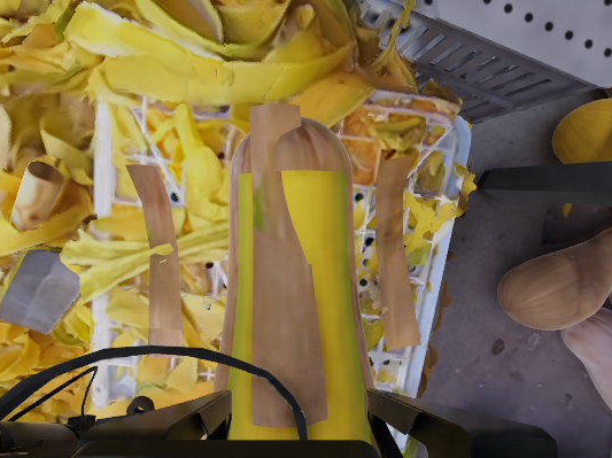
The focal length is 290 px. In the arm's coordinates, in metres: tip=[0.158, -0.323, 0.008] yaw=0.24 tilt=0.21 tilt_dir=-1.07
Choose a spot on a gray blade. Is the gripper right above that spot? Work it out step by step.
Gray blade: pixel (31, 304)
Going straight down, the gripper lands at: (293, 364)
Error right in the picture ≈ -0.314 m
Error up in the picture ≈ -0.046 m (measured in the arm's xy plane; from this camera angle, the point appears above the landing spot)
Picture right, in the arm's axes = (cos(yaw), sin(yaw)) = (cos(0.24), sin(0.24)) = (0.971, 0.238)
Picture up, in the arm's axes = (-sin(yaw), cos(yaw)) = (-0.238, 0.971)
Move = error right × picture right + error up × picture up = -0.314 × (0.971, 0.238) + (-0.046) × (-0.238, 0.971) = (-0.294, -0.119) m
New position = tip + move = (0.158, -0.323) + (-0.294, -0.119) = (-0.136, -0.442) m
Distance to move = √((-0.294)² + (-0.119)²) = 0.317 m
Lined up (within 0.02 m)? 0.317 ≥ 0.02, so no
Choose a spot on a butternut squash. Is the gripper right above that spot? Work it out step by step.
Butternut squash: pixel (315, 188)
Going straight down, the gripper lands at: (293, 364)
Error right in the picture ≈ 0.015 m
Error up in the picture ≈ 0.104 m
Picture right, in the arm's axes = (cos(yaw), sin(yaw)) = (cos(0.24), sin(0.24)) = (0.971, 0.238)
Picture up, in the arm's axes = (-sin(yaw), cos(yaw)) = (-0.238, 0.971)
Move = error right × picture right + error up × picture up = 0.015 × (0.971, 0.238) + 0.104 × (-0.238, 0.971) = (-0.010, 0.105) m
New position = tip + move = (0.158, -0.323) + (-0.010, 0.105) = (0.148, -0.218) m
Distance to move = √((-0.010)² + 0.105²) = 0.105 m
Lined up (within 0.02 m)? 0.105 ≥ 0.02, so no
